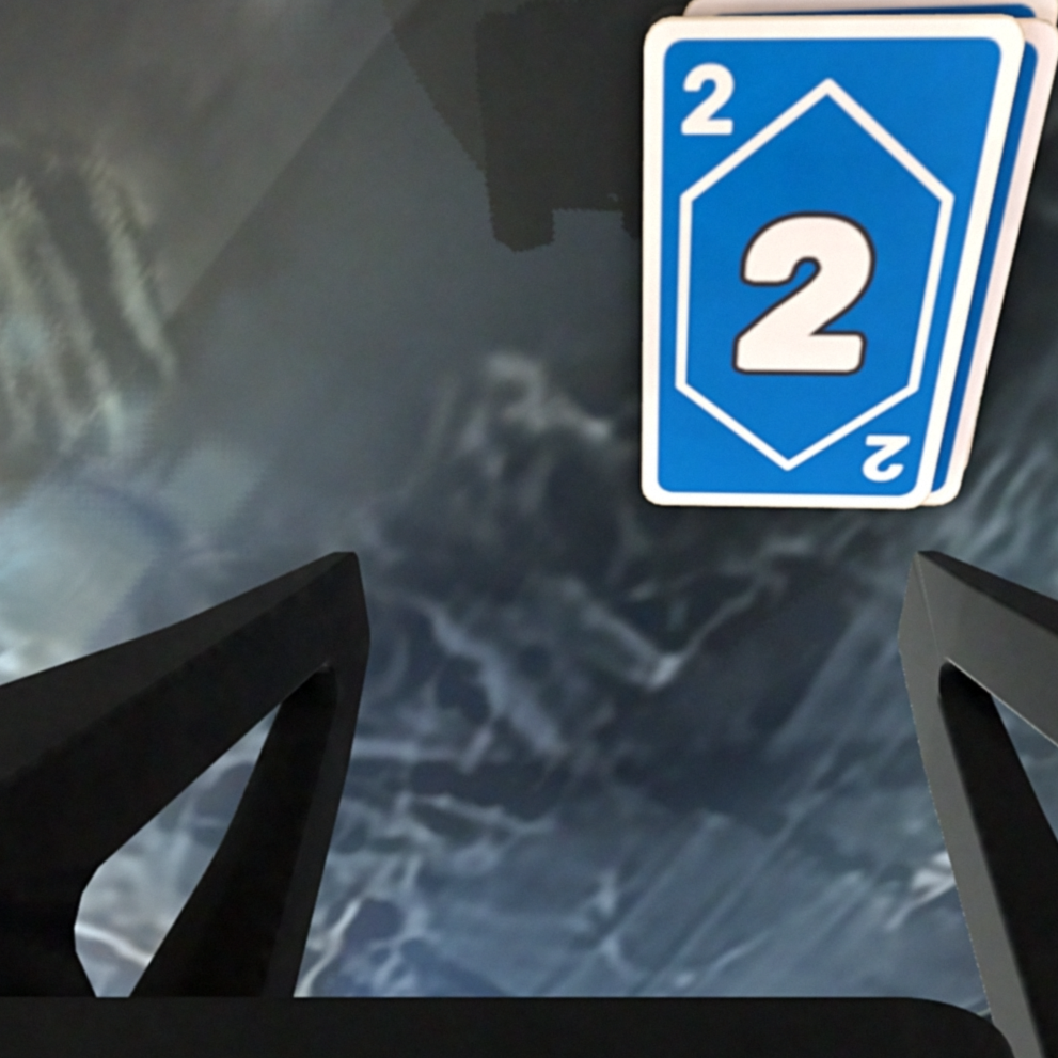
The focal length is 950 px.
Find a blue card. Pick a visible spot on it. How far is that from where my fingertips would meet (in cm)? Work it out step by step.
Where the fingertips would meet: at (635, 594), depth ≈ 11.9 cm
Blue card: at (826, 318), depth ≈ 16.5 cm
Forward = object depth - fingertip depth = 16.5 - 11.9 = 4.6 cm
Right of the fingertips ≈ 3.4 cm
Down from the fingertips ≈ -4.4 cm
Distance = sqrt(forward^2 + right^2 + down^2) = sqrt(4.6^2 + 3.4^2 + (-4.4)^2) = 7.2 cm
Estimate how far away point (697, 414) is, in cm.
17.7
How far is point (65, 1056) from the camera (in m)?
0.037
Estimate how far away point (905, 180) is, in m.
0.151
